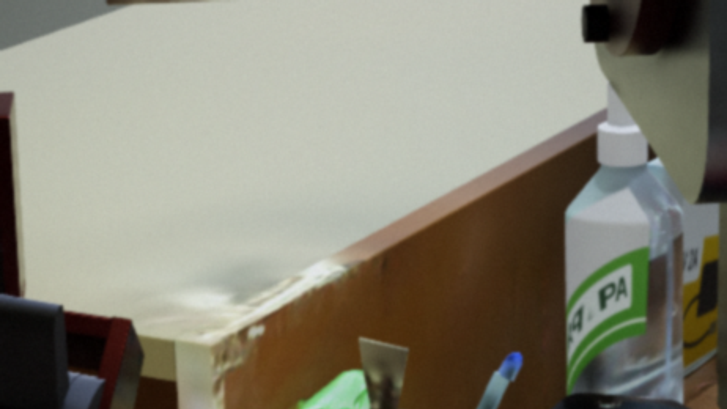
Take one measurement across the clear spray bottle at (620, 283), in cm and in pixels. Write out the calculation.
Actual size ≈ 6.1 cm
Endpoints: (566, 283), (682, 283)
Apparent size = 682 - 566 = 116 px
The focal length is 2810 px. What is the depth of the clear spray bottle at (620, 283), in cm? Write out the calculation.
Depth = focal length × actual size / apparent size = 2810 × 6.1 / 116 = 147.8 cm
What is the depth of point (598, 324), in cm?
147.2
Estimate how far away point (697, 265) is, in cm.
157.0
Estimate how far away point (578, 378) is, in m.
1.49
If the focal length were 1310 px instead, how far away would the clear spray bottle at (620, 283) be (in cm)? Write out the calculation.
Depth = focal length × actual size / apparent size = 1310 × 6.1 / 116 = 68.9 cm
